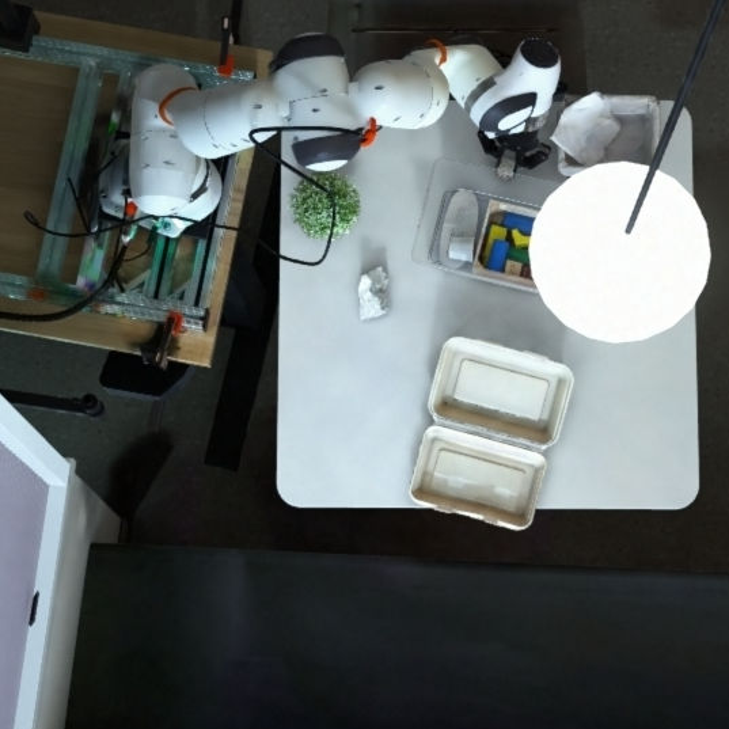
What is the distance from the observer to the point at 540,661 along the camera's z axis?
4.192 metres

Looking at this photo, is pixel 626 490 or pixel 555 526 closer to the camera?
pixel 626 490

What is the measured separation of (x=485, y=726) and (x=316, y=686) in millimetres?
326

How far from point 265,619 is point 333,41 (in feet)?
4.022

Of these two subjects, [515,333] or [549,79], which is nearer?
[549,79]

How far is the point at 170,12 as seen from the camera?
4928mm

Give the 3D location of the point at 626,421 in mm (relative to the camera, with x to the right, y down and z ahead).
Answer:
(473, 103, 4006)

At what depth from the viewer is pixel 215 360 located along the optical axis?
4787 mm

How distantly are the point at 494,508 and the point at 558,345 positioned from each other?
320 millimetres

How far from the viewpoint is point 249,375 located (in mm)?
4687

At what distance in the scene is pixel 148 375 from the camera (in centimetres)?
407.8

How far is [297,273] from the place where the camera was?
406.8 centimetres

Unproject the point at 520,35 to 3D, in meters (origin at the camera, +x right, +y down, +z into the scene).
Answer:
(0.314, -0.661, 4.466)

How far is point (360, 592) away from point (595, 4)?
1.500m

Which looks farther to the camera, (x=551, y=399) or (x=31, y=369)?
(x=31, y=369)

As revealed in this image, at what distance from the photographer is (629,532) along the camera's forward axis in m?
4.701

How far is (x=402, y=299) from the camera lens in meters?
4.055
